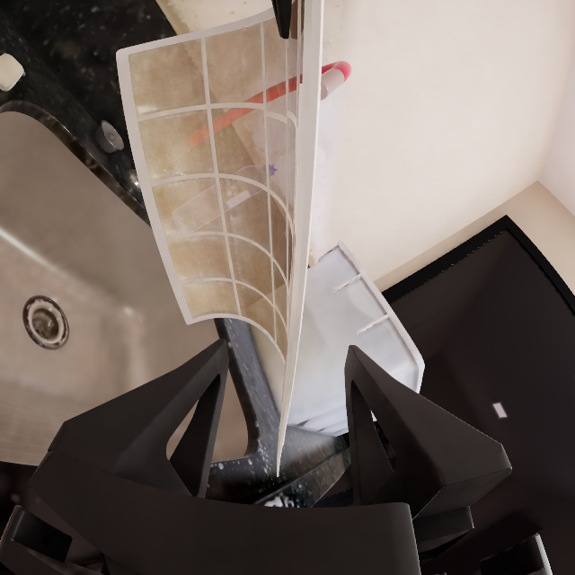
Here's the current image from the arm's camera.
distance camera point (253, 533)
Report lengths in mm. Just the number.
31
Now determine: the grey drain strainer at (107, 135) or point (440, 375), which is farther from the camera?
point (440, 375)
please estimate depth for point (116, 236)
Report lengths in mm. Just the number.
427
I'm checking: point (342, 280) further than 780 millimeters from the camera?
no
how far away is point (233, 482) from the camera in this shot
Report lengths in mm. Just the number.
257
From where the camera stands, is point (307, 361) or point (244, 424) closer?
point (244, 424)
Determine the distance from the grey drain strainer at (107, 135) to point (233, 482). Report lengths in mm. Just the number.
529
